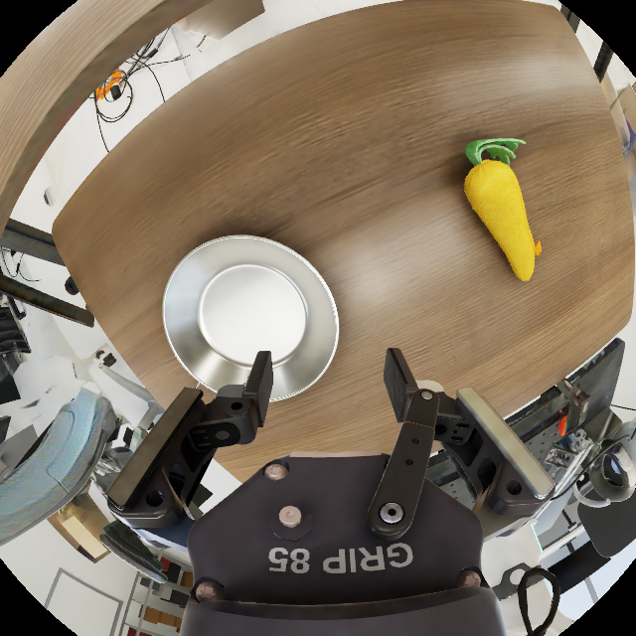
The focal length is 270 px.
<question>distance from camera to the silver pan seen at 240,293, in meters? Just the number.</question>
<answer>0.207</answer>
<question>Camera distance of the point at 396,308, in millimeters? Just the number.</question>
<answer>214</answer>
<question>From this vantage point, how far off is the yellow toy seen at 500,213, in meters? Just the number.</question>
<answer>0.150</answer>
